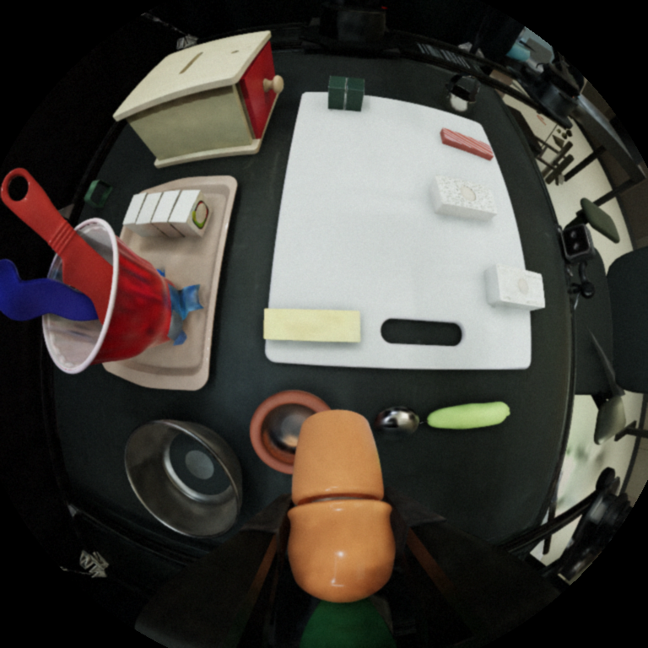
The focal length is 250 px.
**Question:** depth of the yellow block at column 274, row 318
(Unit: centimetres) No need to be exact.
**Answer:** 19

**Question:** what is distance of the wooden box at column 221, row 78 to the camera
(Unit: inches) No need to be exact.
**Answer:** 5

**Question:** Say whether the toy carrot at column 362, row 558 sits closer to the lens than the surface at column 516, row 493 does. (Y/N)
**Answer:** Y

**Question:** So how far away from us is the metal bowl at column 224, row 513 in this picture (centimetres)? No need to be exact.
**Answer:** 17

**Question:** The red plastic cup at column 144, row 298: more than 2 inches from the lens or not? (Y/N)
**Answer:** Y

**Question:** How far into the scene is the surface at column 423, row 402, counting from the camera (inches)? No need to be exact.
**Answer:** 8

